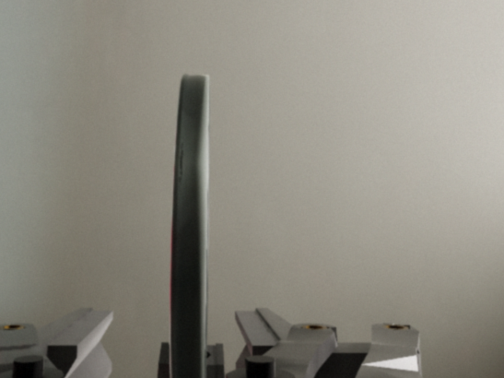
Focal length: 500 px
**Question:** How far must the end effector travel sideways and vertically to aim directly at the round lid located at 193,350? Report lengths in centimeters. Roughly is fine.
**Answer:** 1 centimeter to the right and 1 centimeter down in the end effector's frame.

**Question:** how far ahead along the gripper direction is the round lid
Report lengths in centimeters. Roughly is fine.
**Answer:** Estimated 2 centimeters.

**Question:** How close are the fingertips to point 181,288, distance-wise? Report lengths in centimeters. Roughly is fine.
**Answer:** Approximately 2 centimeters.

